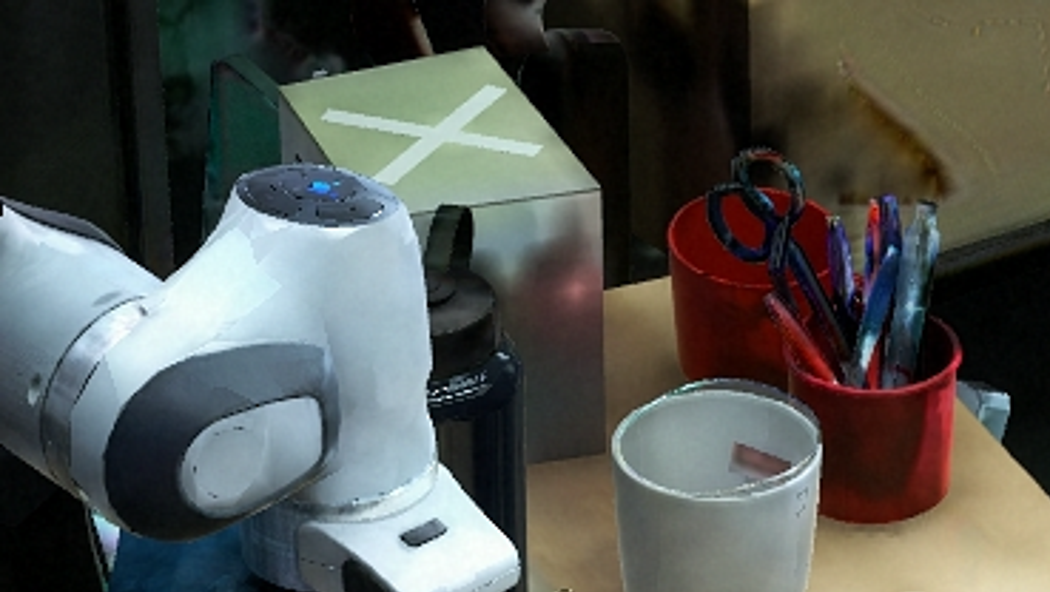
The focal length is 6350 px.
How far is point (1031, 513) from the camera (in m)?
3.173
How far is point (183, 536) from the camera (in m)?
2.642
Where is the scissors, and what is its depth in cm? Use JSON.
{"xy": [764, 209], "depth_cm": 315.1}
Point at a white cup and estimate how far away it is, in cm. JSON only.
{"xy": [698, 505], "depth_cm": 295.6}
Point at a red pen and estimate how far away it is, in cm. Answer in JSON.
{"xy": [798, 331], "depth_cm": 313.9}
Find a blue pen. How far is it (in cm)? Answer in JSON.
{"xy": [875, 325], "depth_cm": 315.1}
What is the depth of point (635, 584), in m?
3.007
